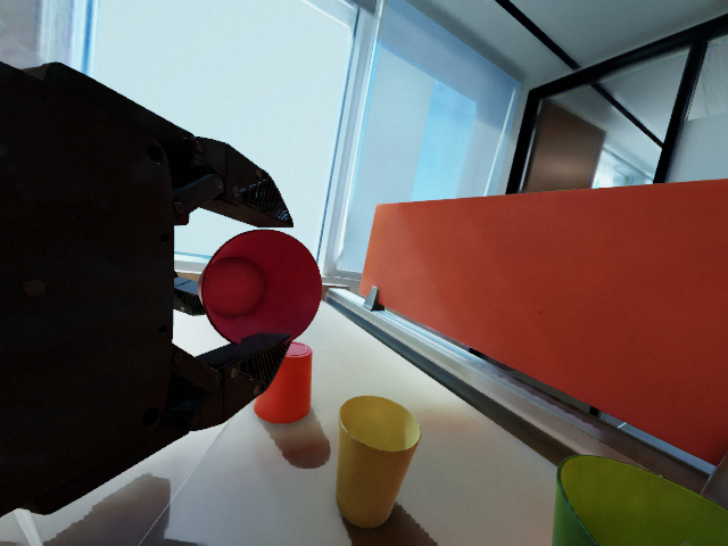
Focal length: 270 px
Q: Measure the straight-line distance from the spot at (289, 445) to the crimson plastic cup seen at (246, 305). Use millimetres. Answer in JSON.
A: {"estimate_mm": 177}
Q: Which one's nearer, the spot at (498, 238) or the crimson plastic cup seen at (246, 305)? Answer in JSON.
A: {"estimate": "crimson plastic cup seen at (246, 305)"}
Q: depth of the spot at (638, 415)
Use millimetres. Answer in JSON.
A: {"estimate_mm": 327}
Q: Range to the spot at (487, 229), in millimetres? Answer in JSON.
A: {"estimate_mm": 525}
